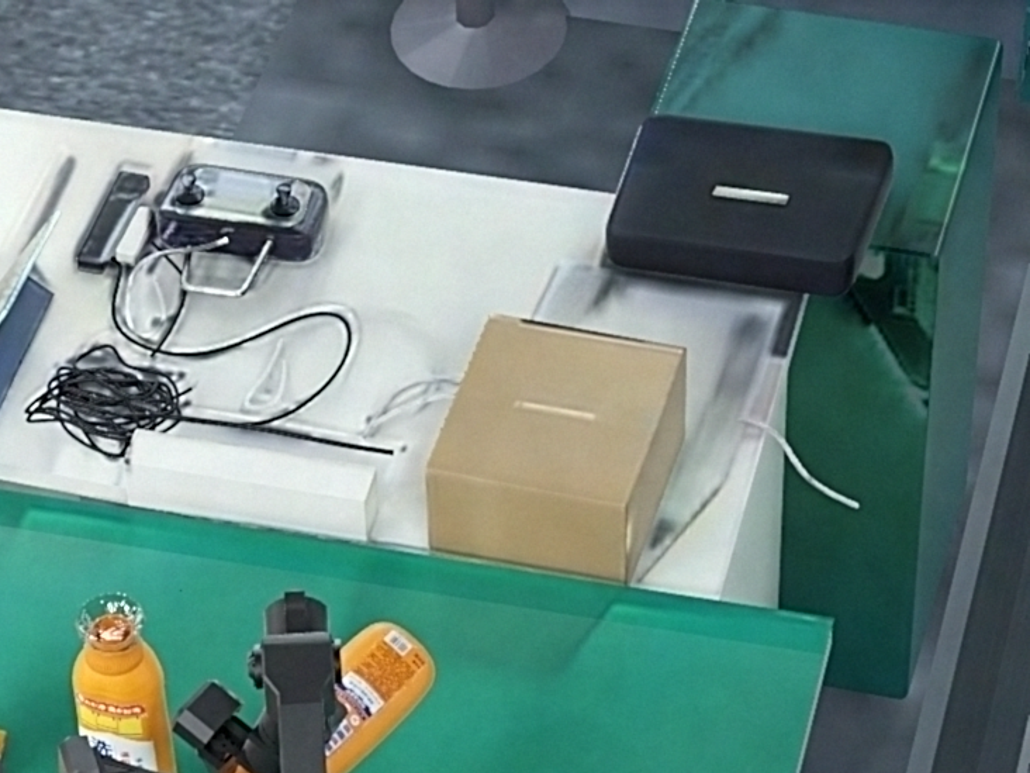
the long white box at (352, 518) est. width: 0.08 m.
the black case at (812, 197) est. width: 0.28 m.
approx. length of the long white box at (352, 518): 0.27 m.
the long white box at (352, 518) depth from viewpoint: 4.39 m.
